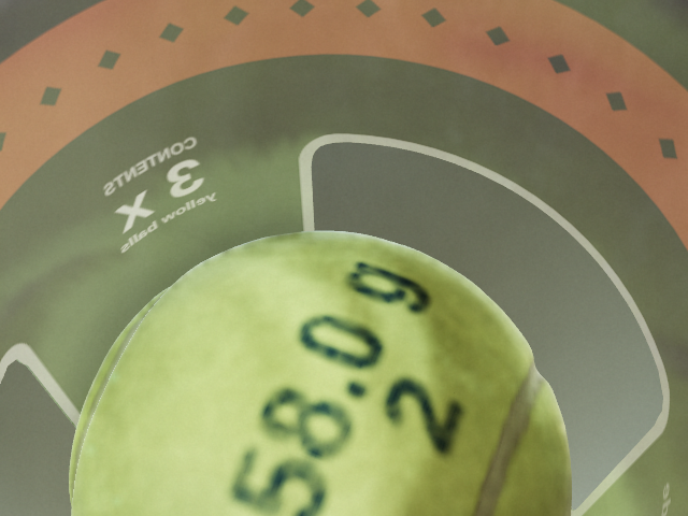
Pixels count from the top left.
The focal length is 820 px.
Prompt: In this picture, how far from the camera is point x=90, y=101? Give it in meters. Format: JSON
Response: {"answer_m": 0.087}

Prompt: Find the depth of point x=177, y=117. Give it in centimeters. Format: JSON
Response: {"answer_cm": 9.7}

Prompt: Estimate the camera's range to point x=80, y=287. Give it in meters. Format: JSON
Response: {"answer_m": 0.103}

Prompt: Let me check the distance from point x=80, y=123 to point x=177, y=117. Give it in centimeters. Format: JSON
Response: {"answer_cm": 1.3}

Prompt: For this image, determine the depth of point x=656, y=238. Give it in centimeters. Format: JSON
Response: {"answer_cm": 8.6}

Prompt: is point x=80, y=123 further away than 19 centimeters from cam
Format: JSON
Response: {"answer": false}

